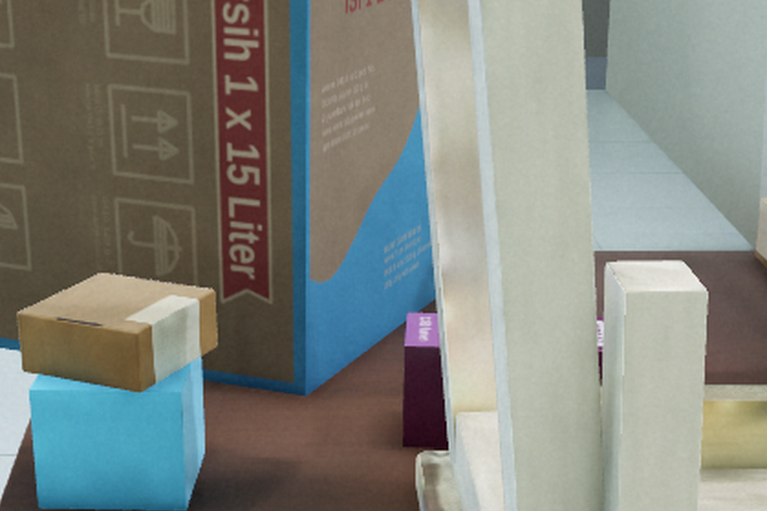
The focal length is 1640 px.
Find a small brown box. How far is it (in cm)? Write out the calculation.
Location: (83, 347)
Endpoints: (16, 316), (215, 346)
Size in the image = √((215 − 16)² + (346 − 316)²) = 201 px
Actual size ≈ 11.7 cm
Distance = focal length × actual size ÷ size in the image = 1640 × 11.7 ÷ 201 = 95.5 cm
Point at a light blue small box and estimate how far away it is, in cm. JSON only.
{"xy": [152, 427], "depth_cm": 92.3}
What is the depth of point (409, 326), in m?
1.041
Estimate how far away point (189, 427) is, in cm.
94.9
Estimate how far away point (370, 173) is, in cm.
115.4
